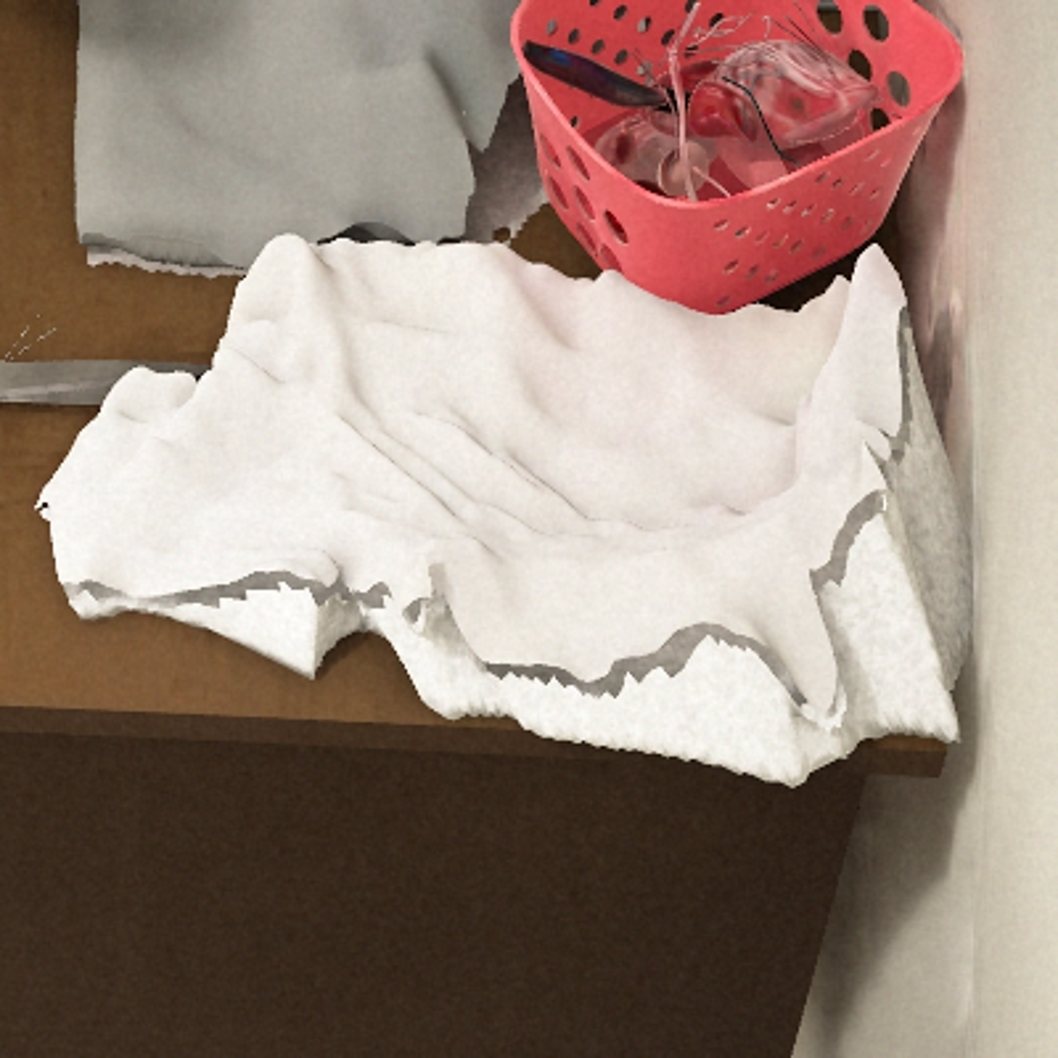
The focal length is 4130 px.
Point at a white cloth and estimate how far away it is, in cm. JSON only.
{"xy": [612, 448], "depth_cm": 144.9}
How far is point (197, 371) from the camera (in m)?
1.480
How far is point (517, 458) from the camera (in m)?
1.448
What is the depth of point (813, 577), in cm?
143.4
